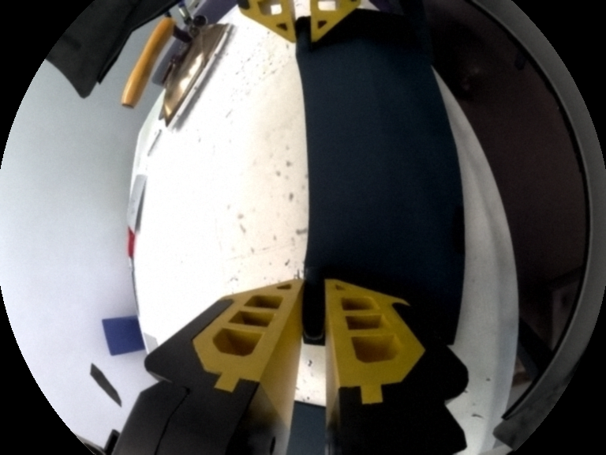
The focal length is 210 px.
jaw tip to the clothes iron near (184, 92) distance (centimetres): 34
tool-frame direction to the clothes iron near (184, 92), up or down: up
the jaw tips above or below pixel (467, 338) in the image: above
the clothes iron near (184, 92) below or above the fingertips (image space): above
